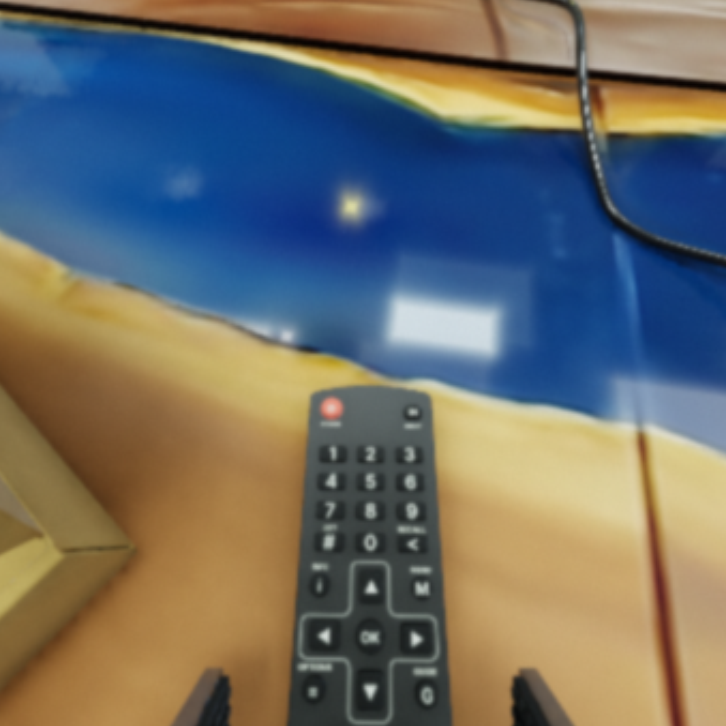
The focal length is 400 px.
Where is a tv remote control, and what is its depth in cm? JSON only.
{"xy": [354, 519], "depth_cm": 13.8}
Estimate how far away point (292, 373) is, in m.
0.181
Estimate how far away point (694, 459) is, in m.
0.165
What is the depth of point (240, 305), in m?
0.196
